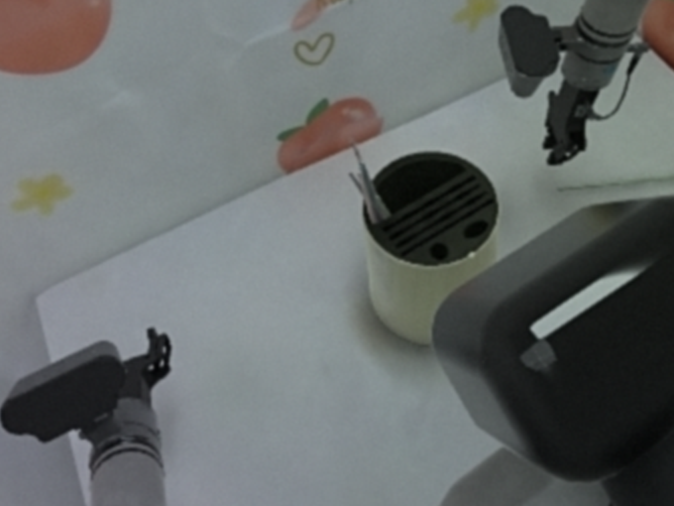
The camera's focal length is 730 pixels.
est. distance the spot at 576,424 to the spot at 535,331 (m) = 0.034
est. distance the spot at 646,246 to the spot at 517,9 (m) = 0.544
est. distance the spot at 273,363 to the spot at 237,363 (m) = 0.047
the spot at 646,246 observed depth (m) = 0.265
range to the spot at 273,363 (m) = 0.922
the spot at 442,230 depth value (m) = 0.766
